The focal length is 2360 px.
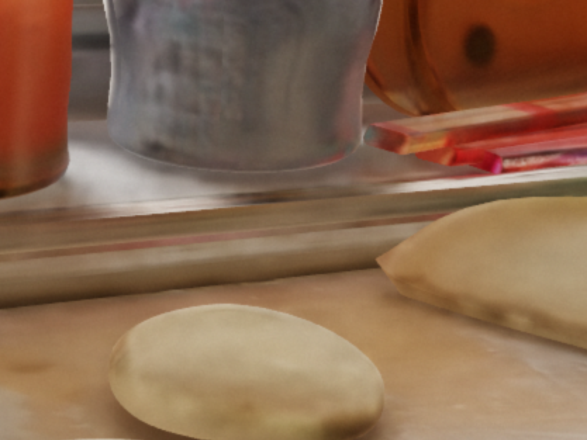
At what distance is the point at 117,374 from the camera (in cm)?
48.4

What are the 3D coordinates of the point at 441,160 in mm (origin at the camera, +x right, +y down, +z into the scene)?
(41, -16, 659)

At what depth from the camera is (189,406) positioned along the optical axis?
468mm

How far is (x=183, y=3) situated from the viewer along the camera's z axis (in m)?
0.62

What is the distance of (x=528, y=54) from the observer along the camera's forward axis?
72.6cm

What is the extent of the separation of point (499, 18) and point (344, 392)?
0.27 meters

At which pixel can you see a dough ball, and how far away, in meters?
(187,359), 0.474 meters

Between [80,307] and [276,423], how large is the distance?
0.11 metres

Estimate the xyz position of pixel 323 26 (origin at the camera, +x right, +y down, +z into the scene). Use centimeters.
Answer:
(0.8, -5.2, 63.2)

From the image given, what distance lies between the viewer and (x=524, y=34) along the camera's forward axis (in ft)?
2.38

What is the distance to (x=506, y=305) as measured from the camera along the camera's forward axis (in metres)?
0.57

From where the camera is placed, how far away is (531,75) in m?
0.73

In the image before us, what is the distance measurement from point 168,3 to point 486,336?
13.3 cm

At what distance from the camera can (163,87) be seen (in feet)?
2.08
